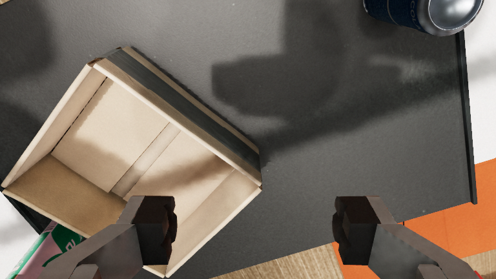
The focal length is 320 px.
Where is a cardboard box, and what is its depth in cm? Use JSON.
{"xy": [185, 150], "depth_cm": 43.1}
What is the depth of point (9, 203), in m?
0.49
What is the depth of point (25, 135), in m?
0.43
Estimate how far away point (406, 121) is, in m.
0.43
